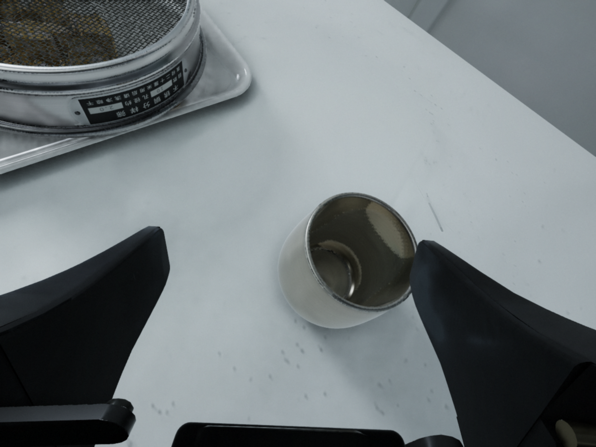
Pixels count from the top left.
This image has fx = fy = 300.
- distance the silver sieve at <131, 92> and the surface at <429, 348>
Answer in cm.
- 28.5 centimeters
- Depth estimate for the metal cup at <366, 251>, please. Answer in cm.
- 21.3 centimeters
- What's the camera's distance to the surface at <91, 21> (cm)?
- 23.2 centimeters
- Camera distance of the silver sieve at <131, 92> (cm)?
- 20.1 centimeters
- Seen from the camera, which is farther off, the surface at <370, 56> or the surface at <295, 221>?
- the surface at <370, 56>
- What distance is the surface at <429, 348> from the camera at (cm)?
- 22.8 centimeters
